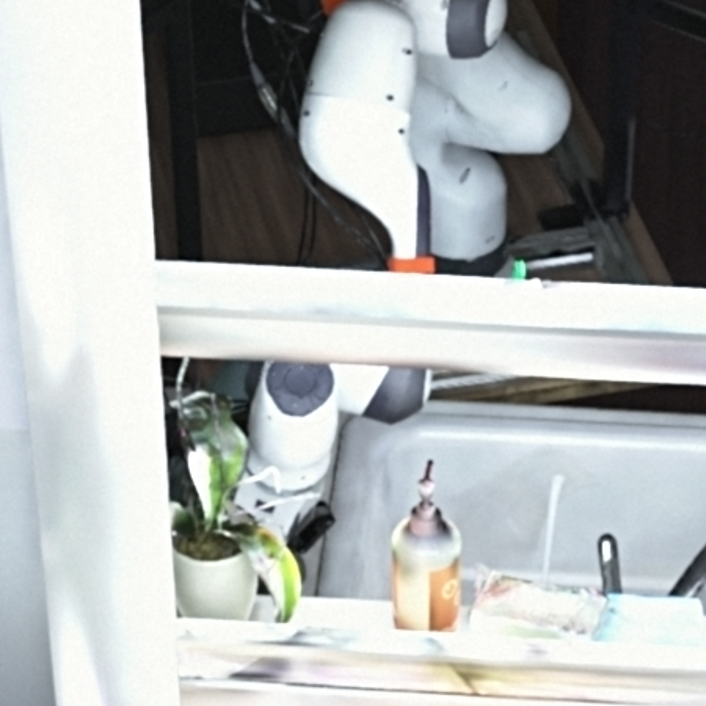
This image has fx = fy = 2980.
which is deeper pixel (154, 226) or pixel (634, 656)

pixel (154, 226)

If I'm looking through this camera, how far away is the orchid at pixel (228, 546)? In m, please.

2.71 metres

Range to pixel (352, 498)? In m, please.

3.28 metres

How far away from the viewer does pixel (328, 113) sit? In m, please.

2.96 metres

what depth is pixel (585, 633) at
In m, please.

2.73 metres

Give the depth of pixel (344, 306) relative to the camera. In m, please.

2.41 metres

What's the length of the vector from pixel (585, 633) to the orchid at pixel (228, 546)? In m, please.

0.34 metres

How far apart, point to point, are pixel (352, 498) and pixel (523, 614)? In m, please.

0.56 metres

